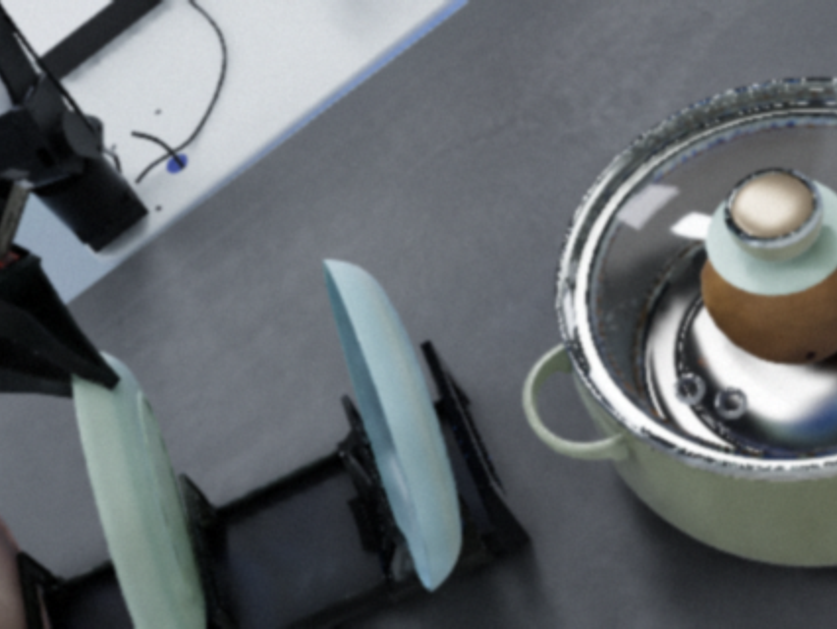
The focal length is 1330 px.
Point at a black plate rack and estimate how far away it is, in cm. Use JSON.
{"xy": [315, 559], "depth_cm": 84.4}
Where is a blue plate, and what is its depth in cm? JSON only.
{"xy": [358, 307], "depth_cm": 69.4}
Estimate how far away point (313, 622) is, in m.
0.812
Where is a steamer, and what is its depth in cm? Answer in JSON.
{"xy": [771, 521], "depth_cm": 66.7}
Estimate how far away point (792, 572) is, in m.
0.738
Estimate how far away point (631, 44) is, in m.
0.976
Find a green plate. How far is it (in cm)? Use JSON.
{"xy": [107, 427], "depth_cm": 67.7}
